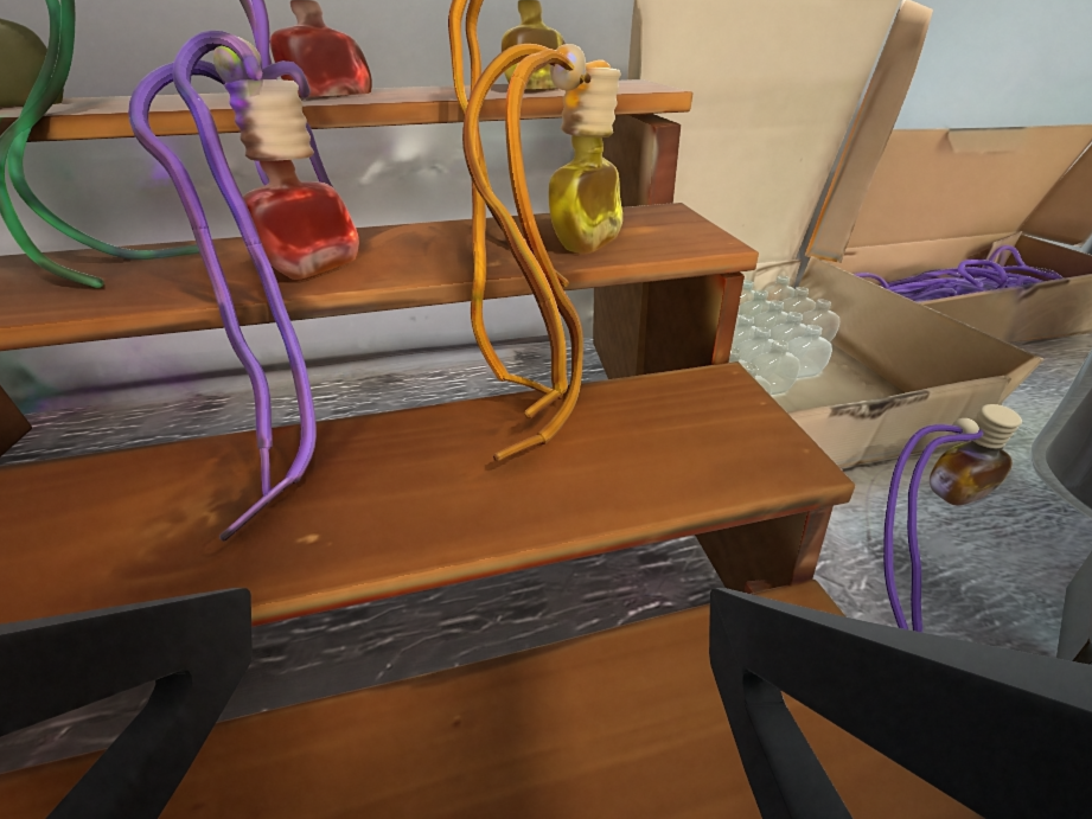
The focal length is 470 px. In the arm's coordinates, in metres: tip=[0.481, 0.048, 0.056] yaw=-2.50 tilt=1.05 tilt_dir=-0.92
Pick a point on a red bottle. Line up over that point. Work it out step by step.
Red bottle: pixel (283, 209)
Going straight down, the gripper lands at: (506, 786)
Gap right in the image ≈ -0.078 m
Gap up in the image ≈ 0.117 m
Image right, in the arm's axes = (cos(yaw), sin(yaw)) = (cos(-2.50), sin(-2.50)) = (-0.801, -0.598)
Image up, in the arm's axes = (-sin(yaw), cos(yaw)) = (0.598, -0.801)
Move = gap right × image right + gap up × image up = -0.078 × (-0.801, -0.598) + 0.117 × (0.598, -0.801) = (0.132, -0.047) m
Goal = tip + move = (0.481, 0.048) + (0.132, -0.047) = (0.613, 0.001) m
Length of the move = √(0.132² + (-0.047)²) = 0.140 m
Lined up to begin with (within 0.02 m)? 0.140 ≥ 0.02, so no
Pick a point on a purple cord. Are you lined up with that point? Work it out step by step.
Purple cord: pixel (260, 33)
Going straight down, the gripper lands at: (506, 786)
Gap right in the image ≈ -0.092 m
Gap up in the image ≈ 0.160 m
Image right, in the arm's axes = (cos(yaw), sin(yaw)) = (cos(-2.50), sin(-2.50)) = (-0.801, -0.598)
Image up, in the arm's axes = (-sin(yaw), cos(yaw)) = (0.598, -0.801)
Move = gap right × image right + gap up × image up = -0.092 × (-0.801, -0.598) + 0.160 × (0.598, -0.801) = (0.169, -0.073) m
Goal = tip + move = (0.481, 0.048) + (0.169, -0.073) = (0.650, -0.025) m
Length of the move = √(0.169² + (-0.073)²) = 0.184 m
Lined up (within 0.02 m)? 0.184 ≥ 0.02, so no
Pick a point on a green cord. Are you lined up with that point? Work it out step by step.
Green cord: pixel (12, 149)
Going straight down, the gripper lands at: (506, 786)
Gap right in the image ≈ -0.180 m
Gap up in the image ≈ 0.135 m
Image right, in the arm's axes = (cos(yaw), sin(yaw)) = (cos(-2.50), sin(-2.50)) = (-0.801, -0.598)
Image up, in the arm's axes = (-sin(yaw), cos(yaw)) = (0.598, -0.801)
Move = gap right × image right + gap up × image up = -0.180 × (-0.801, -0.598) + 0.135 × (0.598, -0.801) = (0.225, 0.000) m
Goal = tip + move = (0.481, 0.048) + (0.225, 0.000) = (0.706, 0.048) m
Length of the move = √(0.225² + 0.000²) = 0.225 m
Lined up (within 0.02 m)? 0.225 ≥ 0.02, so no
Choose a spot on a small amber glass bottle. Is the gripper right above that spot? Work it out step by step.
Small amber glass bottle: pixel (960, 482)
Going straight down, the gripper lands at: (506, 786)
Gap right in the image ≈ 0.252 m
Gap up in the image ≈ 0.149 m
Image right, in the arm's axes = (cos(yaw), sin(yaw)) = (cos(-2.50), sin(-2.50)) = (-0.801, -0.598)
Image up, in the arm's axes = (-sin(yaw), cos(yaw)) = (0.598, -0.801)
Move = gap right × image right + gap up × image up = 0.252 × (-0.801, -0.598) + 0.149 × (0.598, -0.801) = (-0.113, -0.270) m
Goal = tip + move = (0.481, 0.048) + (-0.113, -0.270) = (0.368, -0.222) m
Length of the move = √((-0.113)² + (-0.270)²) = 0.293 m
Lined up (within 0.02 m)? 0.293 ≥ 0.02, so no
